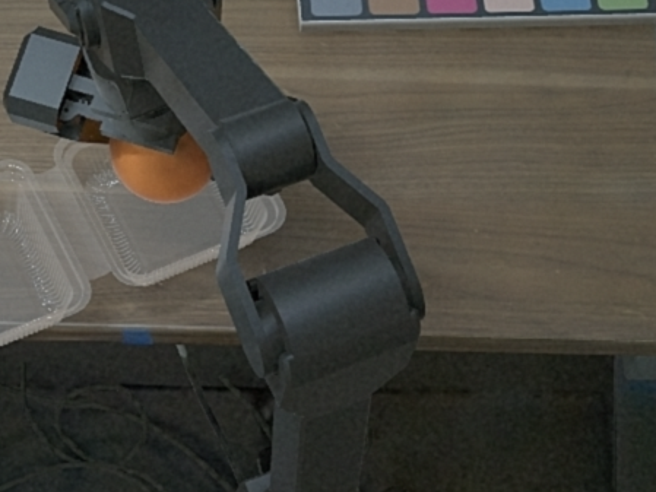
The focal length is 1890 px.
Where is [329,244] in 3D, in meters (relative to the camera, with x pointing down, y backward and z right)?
(-0.001, -1.350, 0.001)

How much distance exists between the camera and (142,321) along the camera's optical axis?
130.8 cm

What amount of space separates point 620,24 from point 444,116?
0.165 metres

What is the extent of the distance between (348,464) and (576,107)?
513 mm

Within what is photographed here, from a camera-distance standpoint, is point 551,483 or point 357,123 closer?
point 357,123

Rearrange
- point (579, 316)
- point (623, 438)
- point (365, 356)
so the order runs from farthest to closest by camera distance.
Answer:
1. point (623, 438)
2. point (579, 316)
3. point (365, 356)

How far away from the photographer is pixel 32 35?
3.952ft

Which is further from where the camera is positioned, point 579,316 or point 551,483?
point 551,483

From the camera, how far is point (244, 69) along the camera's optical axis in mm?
933

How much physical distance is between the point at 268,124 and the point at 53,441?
1.374m

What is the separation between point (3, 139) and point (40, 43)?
0.608 ft

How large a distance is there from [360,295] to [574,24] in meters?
0.649

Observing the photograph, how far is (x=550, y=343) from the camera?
1334 mm

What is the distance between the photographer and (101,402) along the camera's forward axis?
222.8 cm

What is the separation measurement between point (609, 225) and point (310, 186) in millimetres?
219

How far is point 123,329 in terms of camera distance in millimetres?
1306

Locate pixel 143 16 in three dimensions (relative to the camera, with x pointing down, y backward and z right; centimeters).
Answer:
(-12.0, -98.8, -9.6)

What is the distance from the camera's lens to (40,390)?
7.313 feet

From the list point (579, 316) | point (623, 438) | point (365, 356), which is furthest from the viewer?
point (623, 438)

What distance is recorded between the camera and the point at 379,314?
86.8 cm

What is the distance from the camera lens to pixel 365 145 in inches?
54.91

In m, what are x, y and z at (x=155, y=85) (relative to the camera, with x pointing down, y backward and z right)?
(-0.084, -0.992, -0.091)
